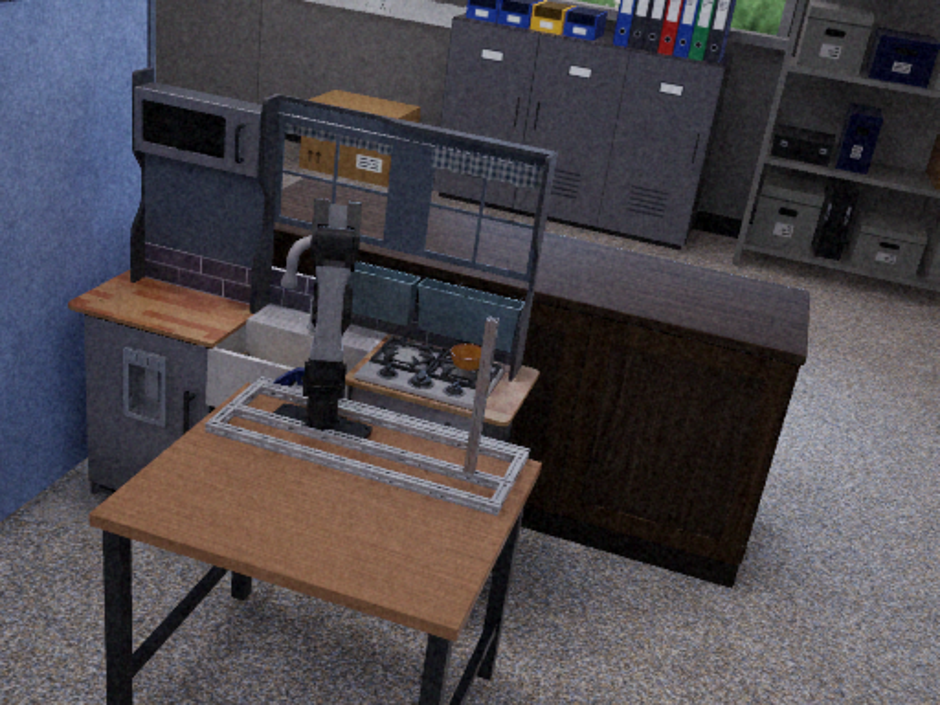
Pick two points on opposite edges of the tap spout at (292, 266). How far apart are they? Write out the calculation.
Physical size ≈ 12.1 cm
Edges: (285, 289), (302, 238)
Apparent size = √((302 - 285)² + (289 - 238)²) = 54 px
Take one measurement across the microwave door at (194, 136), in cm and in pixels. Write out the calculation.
Physical size ≈ 15.2 cm
Edges: (189, 163), (202, 101)
Apparent size = √((202 - 189)² + (163 - 101)²) = 63 px
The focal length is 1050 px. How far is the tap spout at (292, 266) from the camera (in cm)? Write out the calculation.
Depth = focal length × physical size / apparent size = 1050 × 12.1 / 54 = 235.3 cm
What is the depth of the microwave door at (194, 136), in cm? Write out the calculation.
Depth = focal length × physical size / apparent size = 1050 × 15.2 / 63 = 253.3 cm
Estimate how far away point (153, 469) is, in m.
1.91
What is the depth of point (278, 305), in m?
2.63
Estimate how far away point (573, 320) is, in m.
2.55
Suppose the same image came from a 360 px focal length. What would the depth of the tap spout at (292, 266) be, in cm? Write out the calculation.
Depth = focal length × physical size / apparent size = 360 × 12.1 / 54 = 80.7 cm
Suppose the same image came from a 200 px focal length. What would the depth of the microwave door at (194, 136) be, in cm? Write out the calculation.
Depth = focal length × physical size / apparent size = 200 × 15.2 / 63 = 48.3 cm
